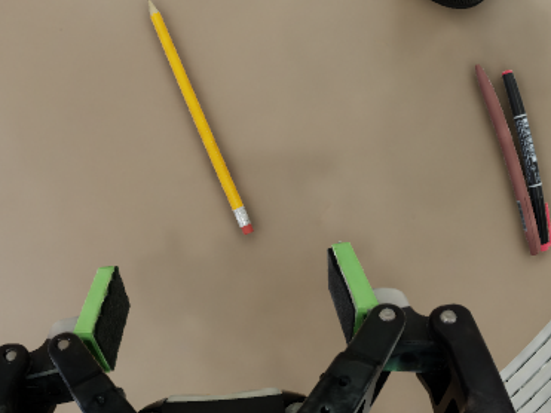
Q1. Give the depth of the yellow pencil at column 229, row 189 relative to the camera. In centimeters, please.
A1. Around 23.9 cm

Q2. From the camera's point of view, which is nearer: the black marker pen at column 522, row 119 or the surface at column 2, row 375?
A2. The surface at column 2, row 375

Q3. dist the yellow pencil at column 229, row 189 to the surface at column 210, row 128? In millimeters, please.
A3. Around 43 mm

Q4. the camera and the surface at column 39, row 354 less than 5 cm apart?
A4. No

